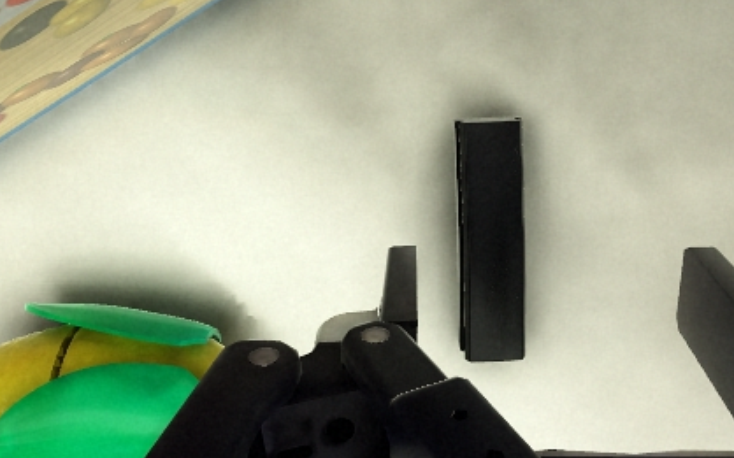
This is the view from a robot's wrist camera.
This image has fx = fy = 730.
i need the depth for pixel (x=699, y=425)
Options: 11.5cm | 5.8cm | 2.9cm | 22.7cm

22.7cm

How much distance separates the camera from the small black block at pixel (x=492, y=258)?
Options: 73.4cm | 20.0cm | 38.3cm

20.0cm

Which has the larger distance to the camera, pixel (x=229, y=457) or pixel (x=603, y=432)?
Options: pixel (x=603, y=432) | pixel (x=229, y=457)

pixel (x=603, y=432)

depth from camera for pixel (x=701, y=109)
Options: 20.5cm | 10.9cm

20.5cm

